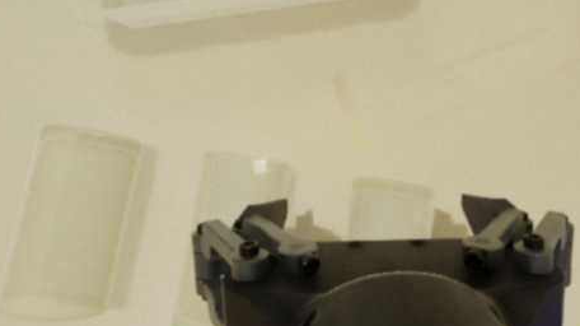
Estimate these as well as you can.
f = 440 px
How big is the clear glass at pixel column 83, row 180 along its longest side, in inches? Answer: 4.6 inches
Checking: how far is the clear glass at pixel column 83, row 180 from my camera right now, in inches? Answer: 10.7 inches
